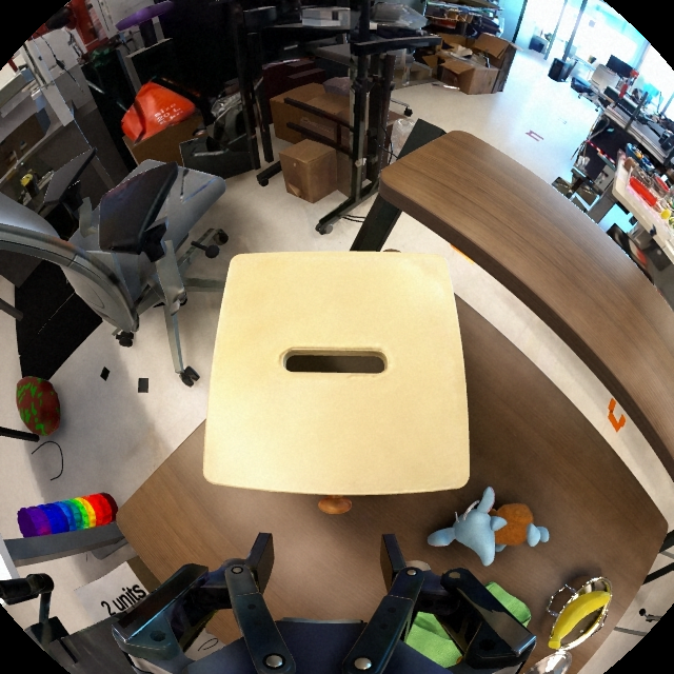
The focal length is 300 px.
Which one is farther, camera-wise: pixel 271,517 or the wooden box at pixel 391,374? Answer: That's pixel 271,517.
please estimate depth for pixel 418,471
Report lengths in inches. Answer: It's 6 in away.
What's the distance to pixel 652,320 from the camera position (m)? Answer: 0.15 m.
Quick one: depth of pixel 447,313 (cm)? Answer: 17 cm or so.
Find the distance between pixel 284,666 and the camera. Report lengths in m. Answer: Roughly 0.05 m from the viewpoint.
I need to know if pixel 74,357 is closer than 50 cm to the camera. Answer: No
